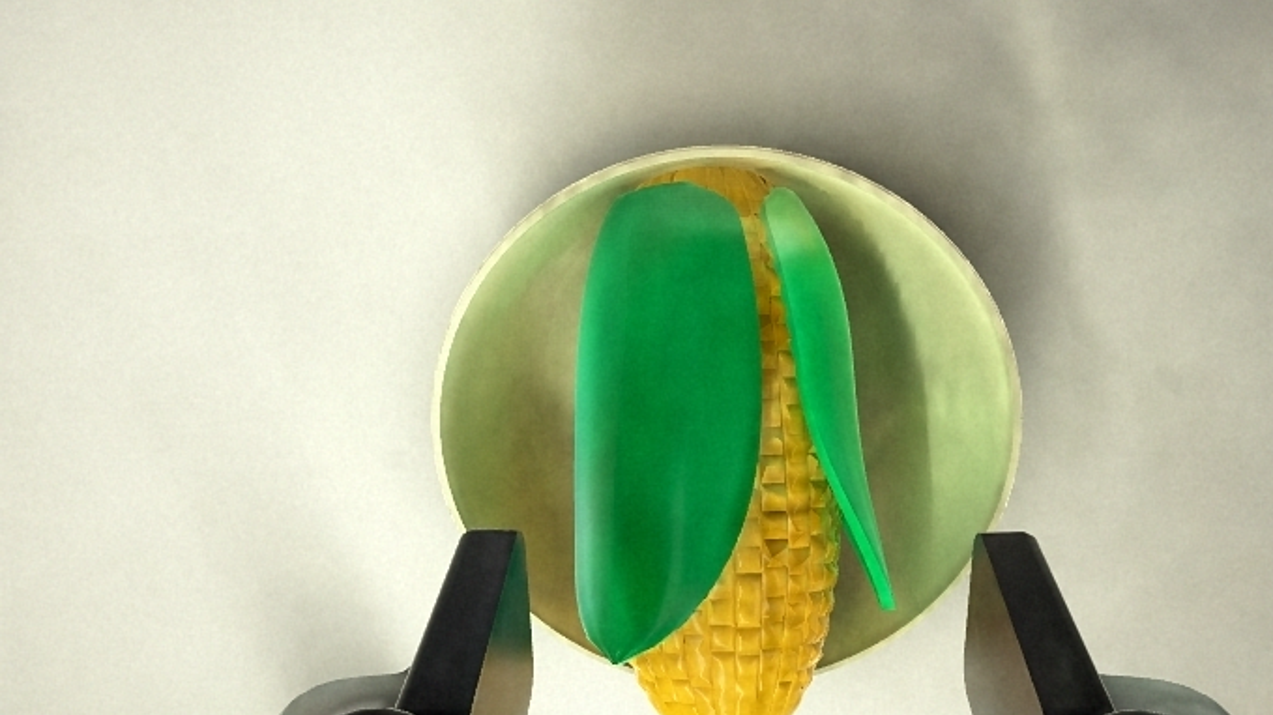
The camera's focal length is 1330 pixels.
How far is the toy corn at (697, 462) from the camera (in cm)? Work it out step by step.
Real span ≈ 4.0 cm
Endpoints: (575, 483), (859, 436)
Span in pixels = sqrt((859 - 575)^2 + (483 - 436)^2) = 288 px
Depth = focal length * real span / span in pixels = 1330 * 4.0 / 288 = 18.5 cm
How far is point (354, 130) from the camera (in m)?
0.203
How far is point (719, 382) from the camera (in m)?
0.172
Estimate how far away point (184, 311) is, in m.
0.216
